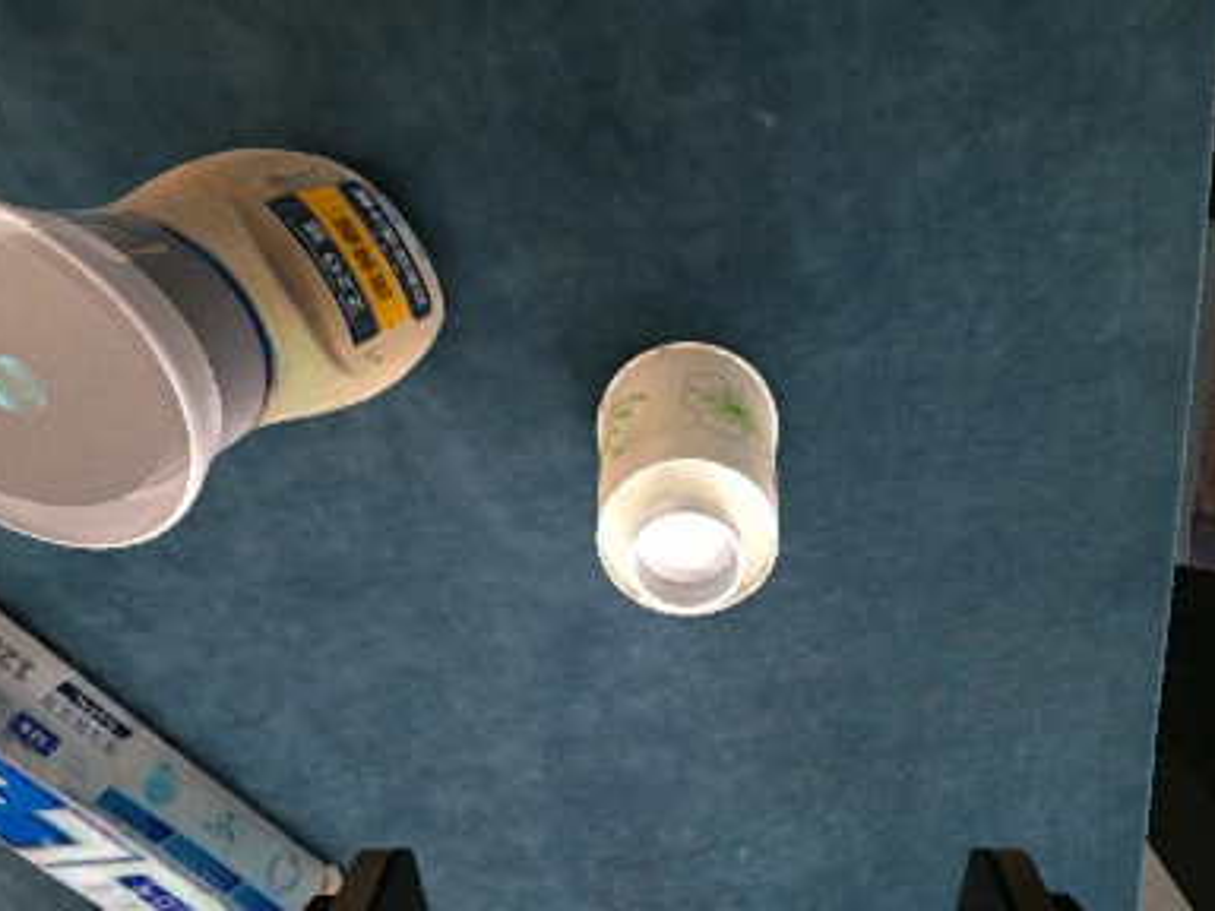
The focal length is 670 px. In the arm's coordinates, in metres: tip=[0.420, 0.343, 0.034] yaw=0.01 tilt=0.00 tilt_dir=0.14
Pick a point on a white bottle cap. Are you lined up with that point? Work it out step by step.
White bottle cap: at (691, 577)
Spot straight below the gripper: (689, 541)
Error right in the image: about 0.001 m
Error up in the image: about -0.012 m
Image right, in the arm's axes = (cos(yaw), sin(yaw)) = (cos(0.01), sin(0.01)) = (1.000, 0.010)
Image up, in the arm's axes = (-sin(yaw), cos(yaw)) = (-0.010, 1.000)
Move = error right * image right + error up * image up = 0.001 * (1.000, 0.010) + (-0.012) * (-0.010, 1.000) = (0.001, -0.012) m
Target = tip + move = (0.420, 0.343) + (0.001, -0.012) = (0.421, 0.331) m
Length of the move = sqrt(0.001^2 + (-0.012)^2) = 0.012 m
Lined up (within 0.02 m)? 0.012 < 0.02, so yes
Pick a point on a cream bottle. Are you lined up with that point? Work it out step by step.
Cream bottle: at (362, 311)
Spot straight below the gripper: (689, 541)
Error right in the image: about -0.092 m
Error up in the image: about 0.063 m
Image right, in the arm's axes = (cos(yaw), sin(yaw)) = (cos(0.01), sin(0.01)) = (1.000, 0.010)
Image up, in the arm's axes = (-sin(yaw), cos(yaw)) = (-0.010, 1.000)
Move = error right * image right + error up * image up = -0.092 * (1.000, 0.010) + 0.063 * (-0.010, 1.000) = (-0.093, 0.062) m
Target = tip + move = (0.420, 0.343) + (-0.093, 0.062) = (0.327, 0.405) m
Length of the move = sqrt((-0.093)^2 + 0.062^2) = 0.112 m
Lined up (within 0.02 m)? 0.112 >= 0.02, so no
